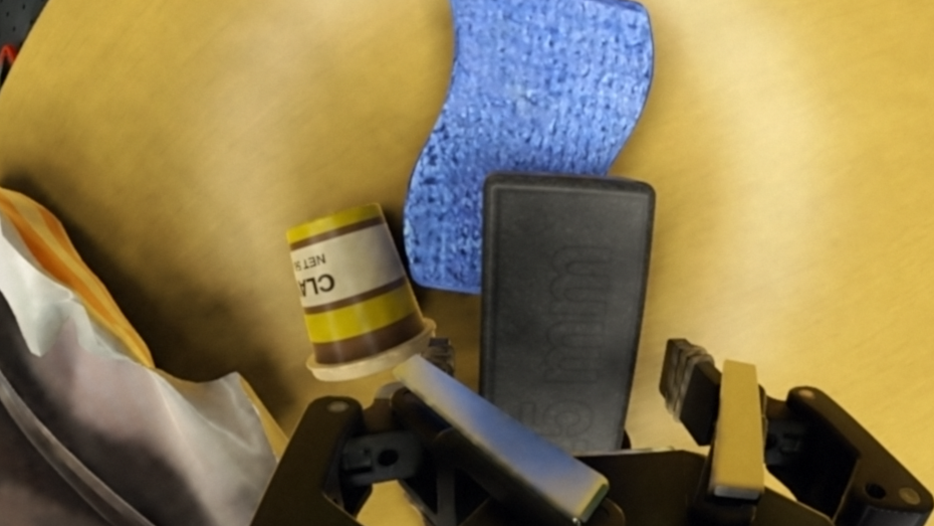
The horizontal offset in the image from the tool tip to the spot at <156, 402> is 0.217 m to the left.
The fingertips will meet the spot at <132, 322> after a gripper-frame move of 0.230 m to the left, 0.012 m down and 0.062 m forward.
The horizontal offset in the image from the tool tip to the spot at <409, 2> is 0.053 m to the left.
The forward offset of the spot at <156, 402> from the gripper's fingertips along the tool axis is 0.050 m.
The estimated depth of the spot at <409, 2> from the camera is 0.148 m.
